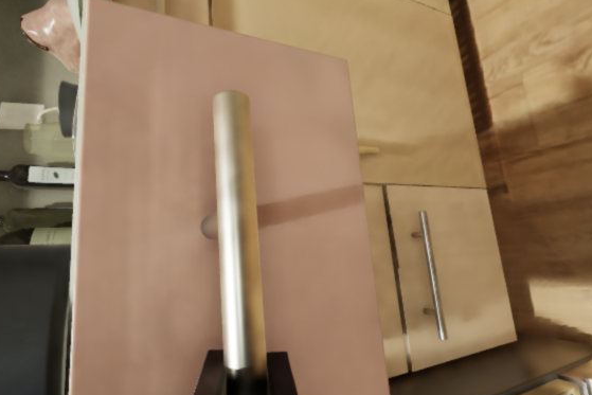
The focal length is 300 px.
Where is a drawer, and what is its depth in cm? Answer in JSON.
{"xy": [456, 237], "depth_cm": 56.1}
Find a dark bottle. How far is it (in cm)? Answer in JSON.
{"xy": [31, 180], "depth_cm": 75.0}
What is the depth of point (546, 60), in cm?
64.4
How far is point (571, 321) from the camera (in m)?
0.603
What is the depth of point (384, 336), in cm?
46.0
